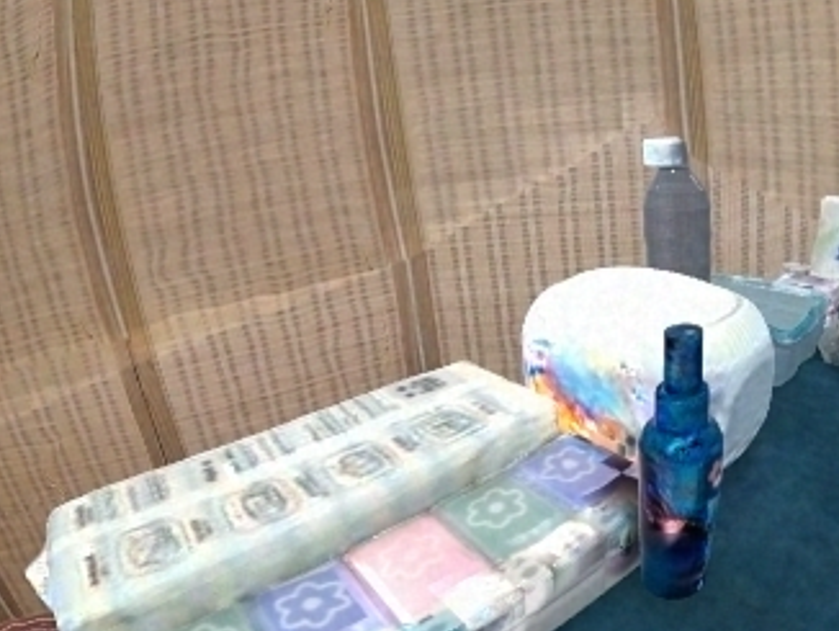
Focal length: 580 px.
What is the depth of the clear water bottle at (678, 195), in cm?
41.7
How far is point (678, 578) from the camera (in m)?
0.25
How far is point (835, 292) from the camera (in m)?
0.56
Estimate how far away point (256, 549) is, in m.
0.24
